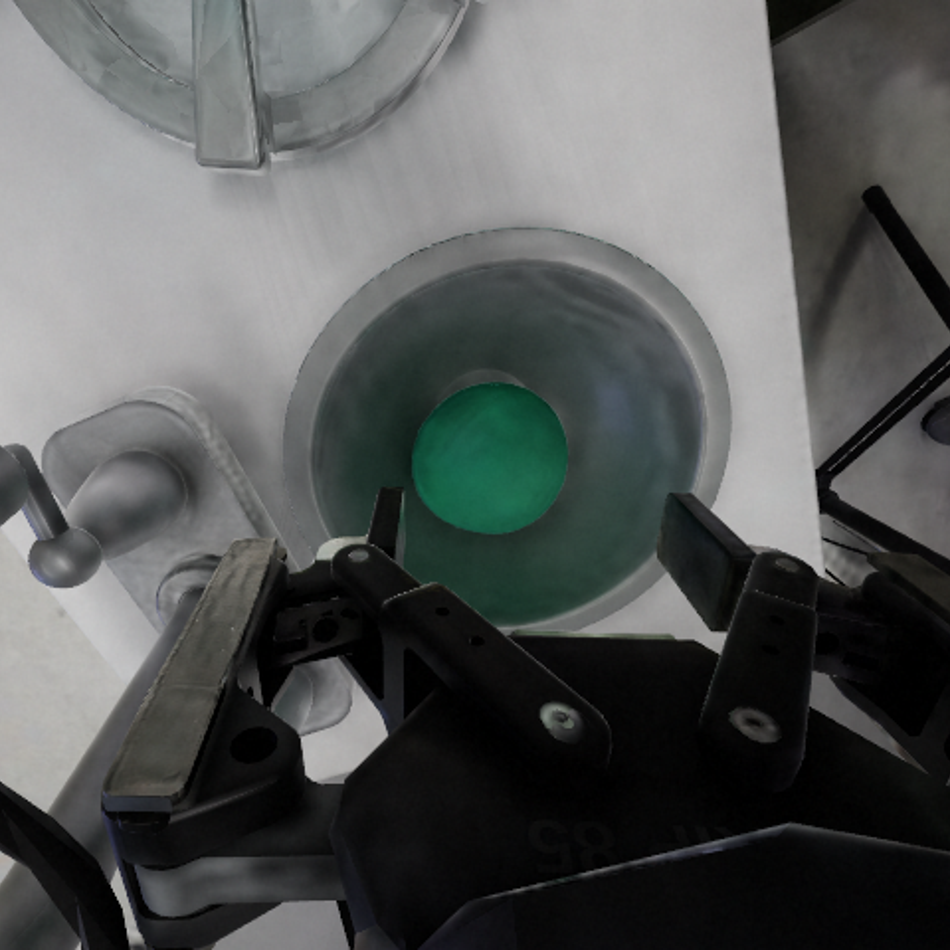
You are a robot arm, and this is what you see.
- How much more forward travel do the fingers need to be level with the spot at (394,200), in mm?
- 33 millimetres
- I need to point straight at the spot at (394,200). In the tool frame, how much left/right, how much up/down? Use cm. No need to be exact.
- 4 centimetres to the left, 9 centimetres up
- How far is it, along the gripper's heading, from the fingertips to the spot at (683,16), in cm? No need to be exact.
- 4 centimetres
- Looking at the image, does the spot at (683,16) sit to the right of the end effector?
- yes
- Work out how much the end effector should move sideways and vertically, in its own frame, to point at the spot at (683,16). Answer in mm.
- 40 millimetres to the right, 134 millimetres up
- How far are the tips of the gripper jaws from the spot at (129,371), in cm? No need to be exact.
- 14 centimetres
